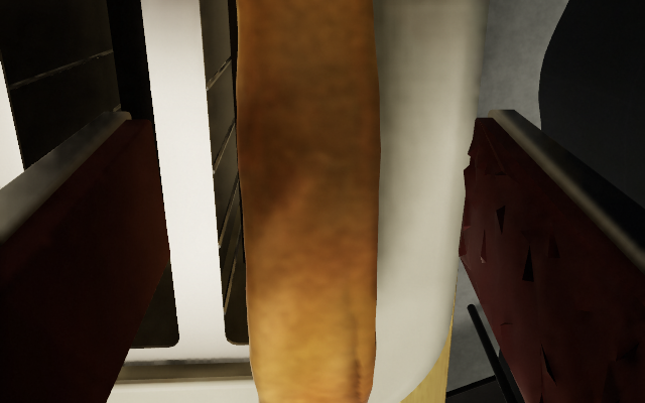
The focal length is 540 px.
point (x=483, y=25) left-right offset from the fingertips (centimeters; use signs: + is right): 3
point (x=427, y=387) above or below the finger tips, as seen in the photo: below
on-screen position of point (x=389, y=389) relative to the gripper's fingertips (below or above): below
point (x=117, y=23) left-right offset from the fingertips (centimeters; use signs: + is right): -6
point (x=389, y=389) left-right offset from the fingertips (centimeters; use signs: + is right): 2
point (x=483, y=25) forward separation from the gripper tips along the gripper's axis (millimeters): 42
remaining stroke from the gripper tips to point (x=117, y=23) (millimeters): 113
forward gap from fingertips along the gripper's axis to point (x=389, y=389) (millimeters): 31
